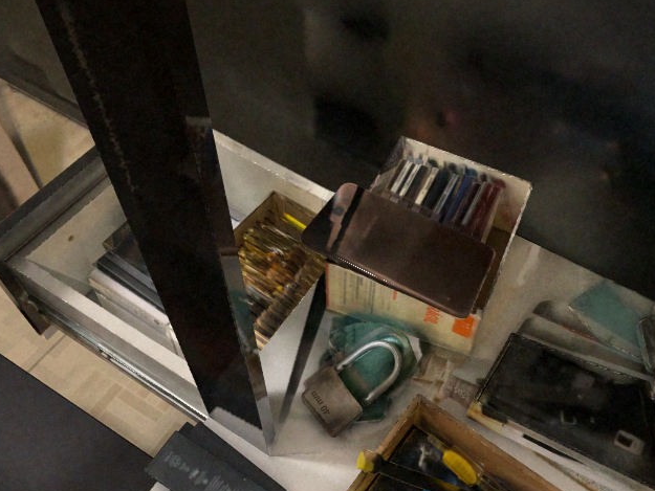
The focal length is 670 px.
Report the longest visible dimension of the dark brown phone @ (375, 226). Measure in centimeters.
15.1 cm
Work out how far the battery @ (202, 430) is from the camera's viewpoint. Measure in centimeters.
53.5 cm
